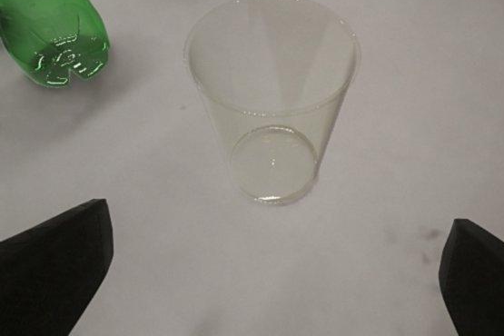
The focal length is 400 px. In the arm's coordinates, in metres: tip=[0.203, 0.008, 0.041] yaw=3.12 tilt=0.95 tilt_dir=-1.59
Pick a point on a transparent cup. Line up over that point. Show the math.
Transparent cup: at (252, 92)
Where the gripper would land: (276, 309)
Gap right in the image ≈ -0.022 m
Gap up in the image ≈ 0.108 m
Image right, in the arm's axes = (cos(yaw), sin(yaw)) = (cos(3.12), sin(3.12)) = (-1.000, 0.022)
Image up, in the arm's axes = (-sin(yaw), cos(yaw)) = (-0.022, -1.000)
Move = gap right · image right + gap up · image up = -0.022 · (-1.000, 0.022) + 0.108 · (-0.022, -1.000) = (0.020, -0.108) m
Target = tip + move = (0.203, 0.008) + (0.020, -0.108) = (0.223, -0.100) m
Length of the move = √(0.020² + (-0.108)²) = 0.110 m
Lined up before moving (within 0.02 m)? 0.110 ≥ 0.02, so no
